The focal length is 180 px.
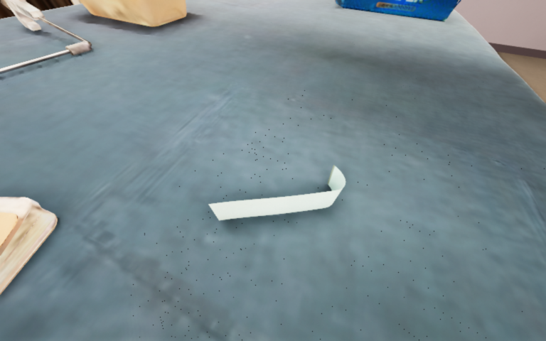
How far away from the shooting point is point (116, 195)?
97 mm

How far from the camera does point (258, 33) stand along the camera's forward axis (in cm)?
26.9

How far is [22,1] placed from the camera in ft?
0.71

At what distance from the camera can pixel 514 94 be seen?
0.18 m

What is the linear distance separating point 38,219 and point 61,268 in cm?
2.6

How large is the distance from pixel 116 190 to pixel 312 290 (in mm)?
114

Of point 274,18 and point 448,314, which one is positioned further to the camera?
point 274,18

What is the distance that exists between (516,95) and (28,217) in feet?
1.26

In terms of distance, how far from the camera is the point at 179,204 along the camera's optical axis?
95 mm

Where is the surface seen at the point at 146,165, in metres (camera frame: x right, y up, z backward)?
(-0.078, 0.003, -0.109)

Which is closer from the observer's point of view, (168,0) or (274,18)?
(168,0)

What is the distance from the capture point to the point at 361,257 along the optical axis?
82 mm

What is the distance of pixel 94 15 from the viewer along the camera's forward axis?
29.2 centimetres

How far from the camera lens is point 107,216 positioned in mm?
89

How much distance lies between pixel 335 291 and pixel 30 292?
0.399 ft

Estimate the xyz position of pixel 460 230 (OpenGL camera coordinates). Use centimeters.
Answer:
(9.7, -3.1, -9.2)

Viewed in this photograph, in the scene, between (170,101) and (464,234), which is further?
(170,101)
